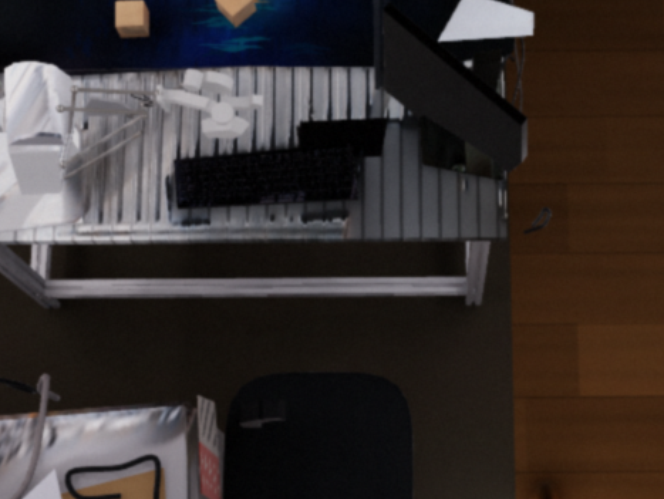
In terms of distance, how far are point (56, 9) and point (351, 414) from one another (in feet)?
3.61

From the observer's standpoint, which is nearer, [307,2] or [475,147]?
[475,147]

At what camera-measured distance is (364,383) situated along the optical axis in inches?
125.03

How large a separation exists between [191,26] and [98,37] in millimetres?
201

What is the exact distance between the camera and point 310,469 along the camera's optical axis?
3.13 m

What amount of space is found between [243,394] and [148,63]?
757 mm

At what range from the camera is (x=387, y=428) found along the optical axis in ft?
10.31

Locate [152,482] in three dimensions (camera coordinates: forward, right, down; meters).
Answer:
(2.872, -0.357, 0.466)

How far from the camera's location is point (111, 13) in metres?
3.14

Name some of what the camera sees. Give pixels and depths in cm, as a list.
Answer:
- monitor (479, 127): 279.8 cm
- computer keyboard (313, 179): 299.4 cm

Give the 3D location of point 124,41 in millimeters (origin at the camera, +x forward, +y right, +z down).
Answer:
(3122, -449, -450)

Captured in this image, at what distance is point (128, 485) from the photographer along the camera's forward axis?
287.4cm

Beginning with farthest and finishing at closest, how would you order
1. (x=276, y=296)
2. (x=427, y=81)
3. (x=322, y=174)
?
(x=276, y=296), (x=322, y=174), (x=427, y=81)

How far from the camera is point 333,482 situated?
3.12 metres

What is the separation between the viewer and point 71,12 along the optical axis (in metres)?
3.15

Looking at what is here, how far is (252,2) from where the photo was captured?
3.07 m

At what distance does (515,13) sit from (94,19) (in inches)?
38.72

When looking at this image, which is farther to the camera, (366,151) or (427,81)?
(366,151)
